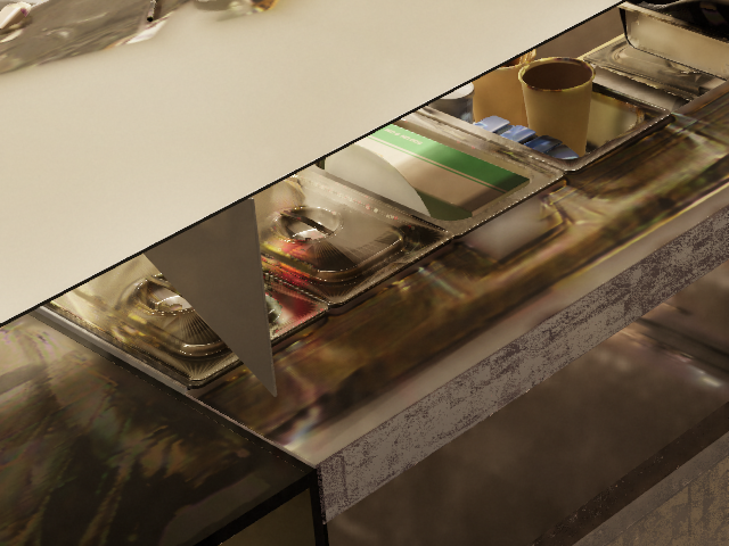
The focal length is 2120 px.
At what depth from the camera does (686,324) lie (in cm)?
237.0

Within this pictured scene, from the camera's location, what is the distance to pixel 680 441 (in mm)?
2196

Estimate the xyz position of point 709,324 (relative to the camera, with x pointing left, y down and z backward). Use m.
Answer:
(-0.385, 0.058, -2.367)

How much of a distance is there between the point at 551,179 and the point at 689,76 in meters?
0.736

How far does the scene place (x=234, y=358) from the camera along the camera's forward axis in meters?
1.924

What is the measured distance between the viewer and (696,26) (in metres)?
2.457

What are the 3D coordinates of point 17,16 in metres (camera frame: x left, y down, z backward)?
(0.316, -0.234, -1.928)

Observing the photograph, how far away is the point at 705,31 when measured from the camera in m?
2.445

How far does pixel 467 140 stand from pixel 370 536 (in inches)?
17.71

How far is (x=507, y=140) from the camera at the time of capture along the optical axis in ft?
7.406

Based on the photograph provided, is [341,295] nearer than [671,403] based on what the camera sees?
Yes

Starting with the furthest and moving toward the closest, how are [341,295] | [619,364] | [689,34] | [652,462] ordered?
[689,34]
[619,364]
[652,462]
[341,295]

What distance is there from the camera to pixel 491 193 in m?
2.150

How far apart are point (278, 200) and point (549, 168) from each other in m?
0.283

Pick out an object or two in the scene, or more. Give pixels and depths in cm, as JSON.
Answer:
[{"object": "steel pan", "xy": [664, 29], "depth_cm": 250.6}, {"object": "pale grey plate", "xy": [382, 175], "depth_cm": 214.9}]

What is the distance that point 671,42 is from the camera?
2508 mm

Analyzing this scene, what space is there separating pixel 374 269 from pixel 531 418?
0.298 metres

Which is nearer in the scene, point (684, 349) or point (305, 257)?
point (305, 257)
